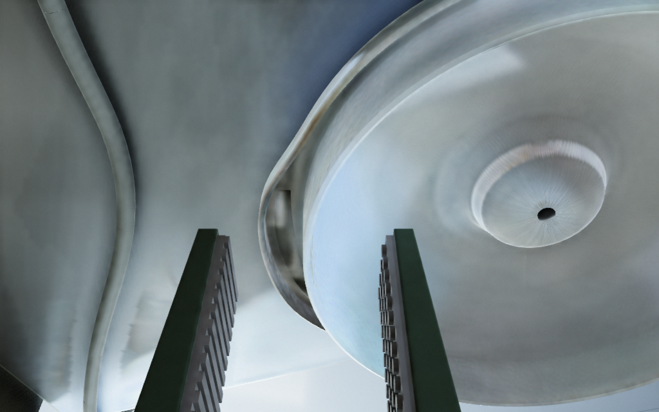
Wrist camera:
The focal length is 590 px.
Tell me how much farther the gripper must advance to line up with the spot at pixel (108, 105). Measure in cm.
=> Around 3.4 centimetres to go.
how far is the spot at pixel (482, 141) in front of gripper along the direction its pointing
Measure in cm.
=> 3.6 centimetres in the pointing direction.
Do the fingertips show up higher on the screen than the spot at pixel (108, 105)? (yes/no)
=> No.
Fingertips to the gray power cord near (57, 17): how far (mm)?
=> It measures 84 millimetres.
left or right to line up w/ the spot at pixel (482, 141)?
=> Right, judging by the image.
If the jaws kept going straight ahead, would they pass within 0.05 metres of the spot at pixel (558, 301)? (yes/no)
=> No
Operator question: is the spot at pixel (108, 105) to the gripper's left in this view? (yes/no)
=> Yes
